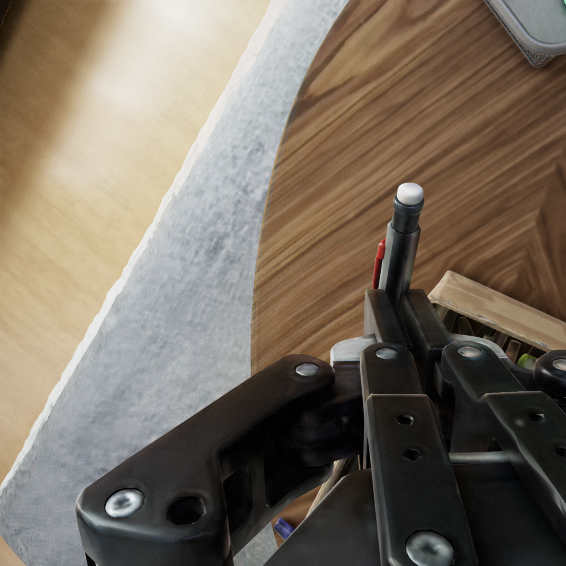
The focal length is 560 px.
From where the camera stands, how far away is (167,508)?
0.084m

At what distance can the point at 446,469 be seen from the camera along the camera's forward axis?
3.30 inches

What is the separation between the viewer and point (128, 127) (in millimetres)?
1510

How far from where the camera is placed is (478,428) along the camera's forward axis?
0.346ft

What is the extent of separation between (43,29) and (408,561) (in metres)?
1.785

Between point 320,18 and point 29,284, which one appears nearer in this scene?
point 320,18

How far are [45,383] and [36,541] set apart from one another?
0.580 m

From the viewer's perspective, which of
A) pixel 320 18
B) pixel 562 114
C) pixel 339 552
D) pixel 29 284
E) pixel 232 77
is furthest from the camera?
pixel 29 284

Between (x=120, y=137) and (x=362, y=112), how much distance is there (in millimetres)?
1280

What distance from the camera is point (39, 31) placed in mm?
1554

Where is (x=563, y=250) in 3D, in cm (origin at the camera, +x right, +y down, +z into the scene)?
(17.4, -2.0, 34.7)

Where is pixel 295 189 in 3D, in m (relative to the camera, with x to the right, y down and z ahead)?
(0.009, -0.066, 0.399)

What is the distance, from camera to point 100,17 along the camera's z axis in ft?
4.880

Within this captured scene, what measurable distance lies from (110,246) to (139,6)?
25.08 inches

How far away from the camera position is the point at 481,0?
13.57 inches

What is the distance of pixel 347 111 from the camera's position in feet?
1.247

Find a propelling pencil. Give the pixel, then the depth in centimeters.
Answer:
(399, 235), 14.8 centimeters
